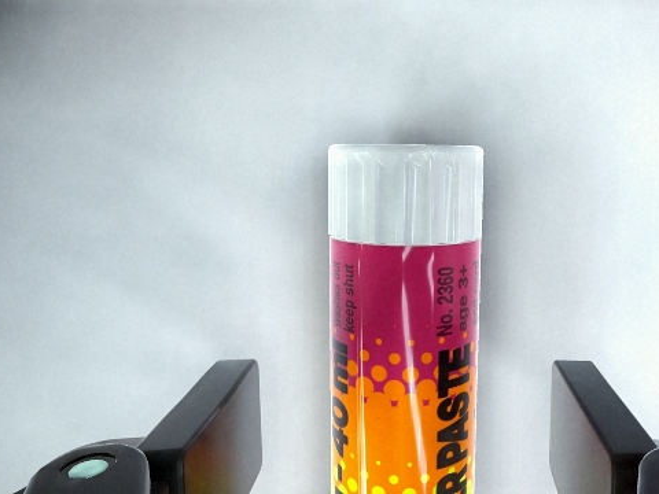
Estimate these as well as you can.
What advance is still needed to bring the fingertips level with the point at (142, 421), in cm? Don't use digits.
two centimetres
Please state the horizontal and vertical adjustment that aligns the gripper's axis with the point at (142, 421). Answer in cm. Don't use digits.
left by six centimetres, then down by one centimetre
